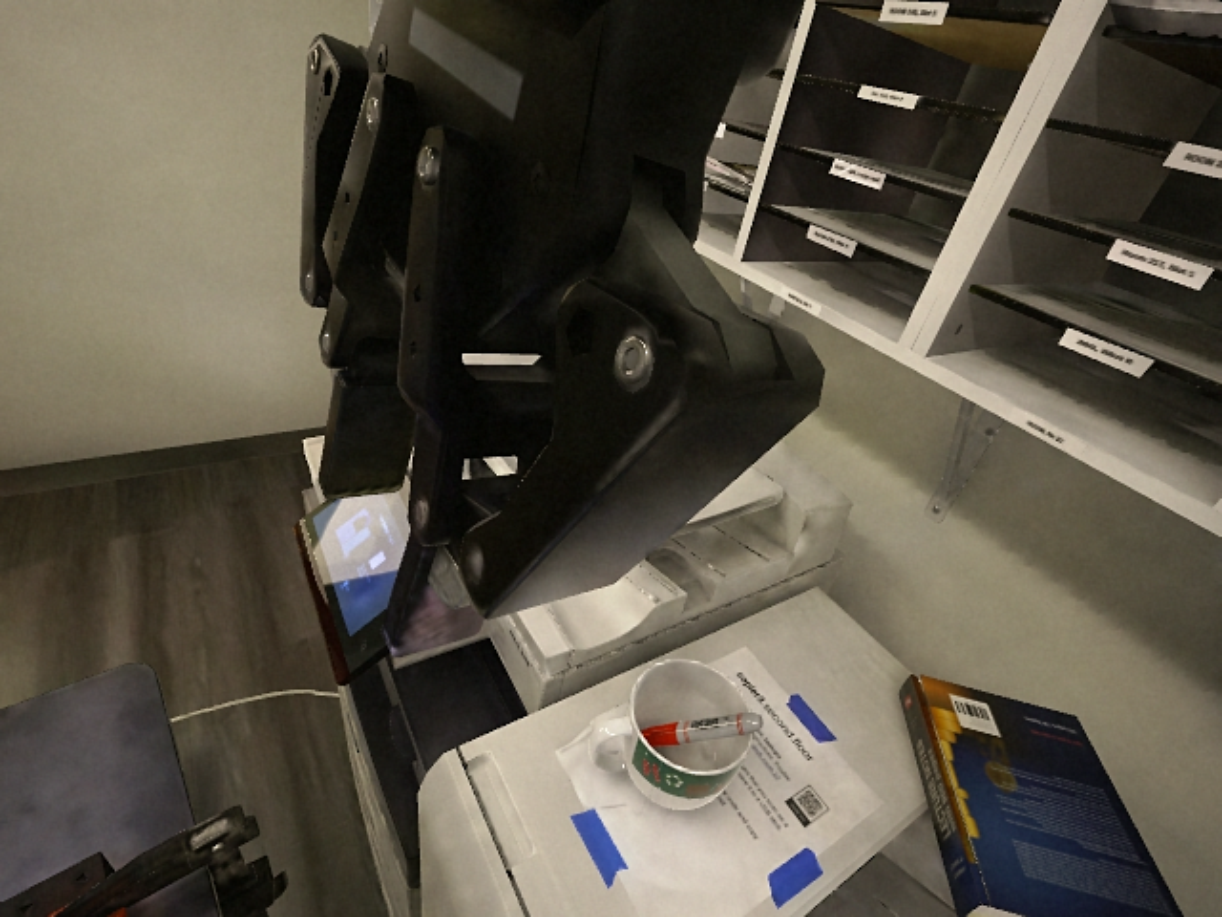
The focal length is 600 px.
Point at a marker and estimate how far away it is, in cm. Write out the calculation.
Location: (741, 721)
Edge pixels: (675, 733), (763, 721)
Apparent size = sqrt((763 - 675)^2 + (733 - 721)^2) = 89 px
Real size: about 8.8 cm
Distance = focal length * real size / apparent size = 600 * 8.8 / 89 = 59.3 cm
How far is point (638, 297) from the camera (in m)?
0.068
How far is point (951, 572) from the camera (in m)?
0.896
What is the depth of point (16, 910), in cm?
34.6
